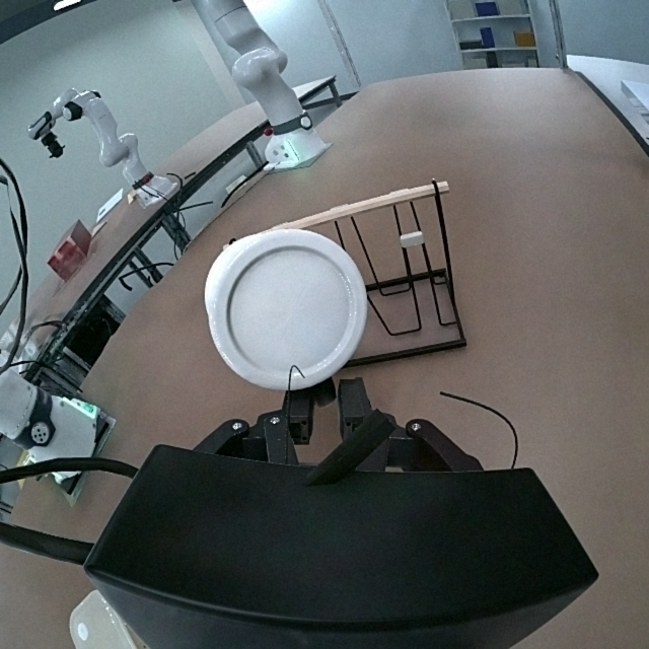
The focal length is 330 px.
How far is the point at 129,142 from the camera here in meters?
1.252

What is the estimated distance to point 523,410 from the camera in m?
0.300

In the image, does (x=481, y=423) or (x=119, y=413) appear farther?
(x=119, y=413)

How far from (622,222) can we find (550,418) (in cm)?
38.7

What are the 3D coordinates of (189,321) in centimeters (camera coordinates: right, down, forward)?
(-26.7, -0.5, 62.3)

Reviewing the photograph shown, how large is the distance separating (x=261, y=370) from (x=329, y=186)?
70.8 centimetres

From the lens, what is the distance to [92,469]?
9.8cm

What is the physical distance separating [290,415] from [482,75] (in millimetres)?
1695

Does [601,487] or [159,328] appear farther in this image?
[159,328]

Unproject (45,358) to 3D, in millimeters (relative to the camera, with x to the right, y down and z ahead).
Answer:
(-1061, 129, 954)

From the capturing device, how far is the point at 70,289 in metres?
1.204

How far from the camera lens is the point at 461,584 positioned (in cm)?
3.5

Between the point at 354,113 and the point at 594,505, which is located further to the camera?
the point at 354,113

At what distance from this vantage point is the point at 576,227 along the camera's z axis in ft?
1.361

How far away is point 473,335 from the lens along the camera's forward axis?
381 millimetres

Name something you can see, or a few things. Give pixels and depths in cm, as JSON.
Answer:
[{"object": "black cup rack", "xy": [432, 322], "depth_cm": 41.0}, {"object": "white mug", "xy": [256, 278], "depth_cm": 16.3}]

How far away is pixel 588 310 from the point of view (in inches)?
13.00

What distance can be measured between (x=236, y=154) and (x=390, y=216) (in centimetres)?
154.7
